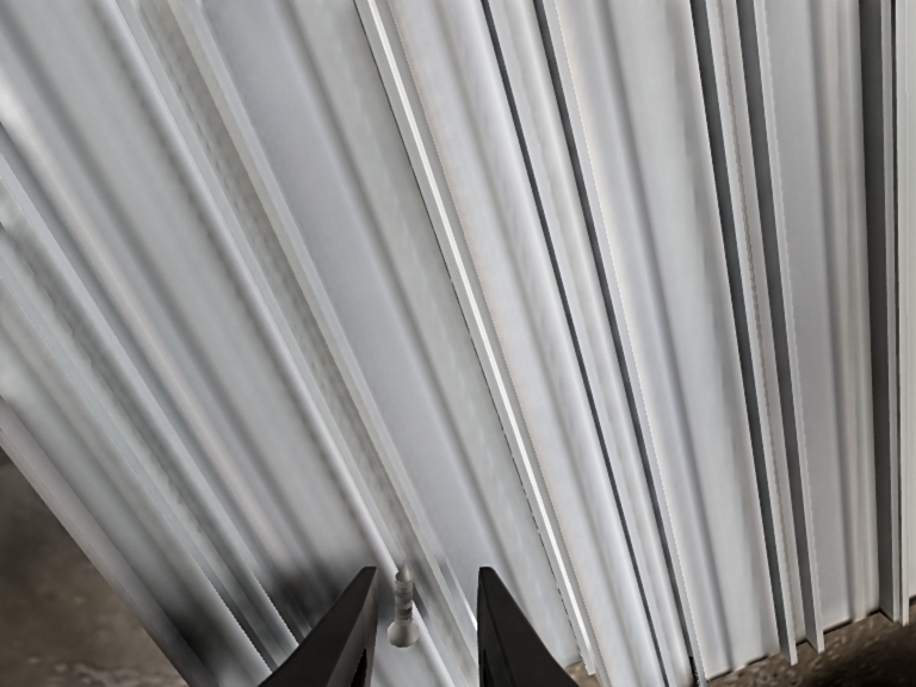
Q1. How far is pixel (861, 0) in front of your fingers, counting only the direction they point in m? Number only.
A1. 0.017

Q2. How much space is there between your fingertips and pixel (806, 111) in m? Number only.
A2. 0.128

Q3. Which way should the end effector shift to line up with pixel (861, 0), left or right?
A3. right

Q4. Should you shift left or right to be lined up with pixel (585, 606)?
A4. right

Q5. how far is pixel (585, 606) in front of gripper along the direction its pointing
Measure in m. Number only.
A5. 0.009

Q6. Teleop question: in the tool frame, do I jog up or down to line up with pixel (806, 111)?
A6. up

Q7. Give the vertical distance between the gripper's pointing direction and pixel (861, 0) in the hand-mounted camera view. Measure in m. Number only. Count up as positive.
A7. 0.119

